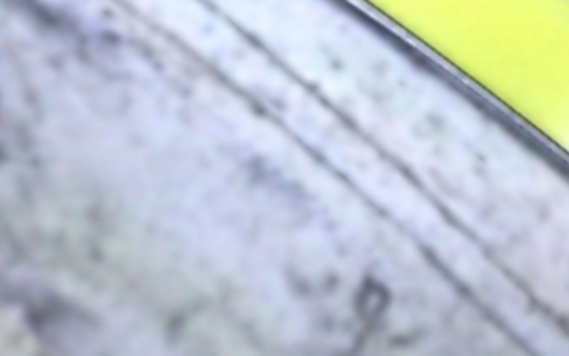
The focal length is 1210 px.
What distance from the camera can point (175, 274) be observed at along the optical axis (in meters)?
0.21

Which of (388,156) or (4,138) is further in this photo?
(388,156)

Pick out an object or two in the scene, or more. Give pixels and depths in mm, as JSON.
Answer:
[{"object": "yellow curved strip", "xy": [518, 39], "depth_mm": 254}]

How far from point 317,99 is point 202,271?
4.5 centimetres

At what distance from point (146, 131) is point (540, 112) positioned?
82 mm

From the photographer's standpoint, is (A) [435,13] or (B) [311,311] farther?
(A) [435,13]

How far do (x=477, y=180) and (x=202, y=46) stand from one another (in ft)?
0.20

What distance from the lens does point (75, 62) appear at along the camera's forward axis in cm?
22.6

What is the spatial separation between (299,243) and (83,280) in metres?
0.04

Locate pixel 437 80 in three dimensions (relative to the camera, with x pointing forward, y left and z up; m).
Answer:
(0.247, -0.031, 0.020)

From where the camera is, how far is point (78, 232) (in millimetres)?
210

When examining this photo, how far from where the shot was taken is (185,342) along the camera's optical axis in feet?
0.67

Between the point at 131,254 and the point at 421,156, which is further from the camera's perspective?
the point at 421,156

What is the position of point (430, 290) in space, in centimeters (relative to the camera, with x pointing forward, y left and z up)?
(22.3, -2.7, -2.1)

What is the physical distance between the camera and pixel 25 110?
0.22 m

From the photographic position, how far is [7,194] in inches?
8.26

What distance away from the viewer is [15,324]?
0.20m

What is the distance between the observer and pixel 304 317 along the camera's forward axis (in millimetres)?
214
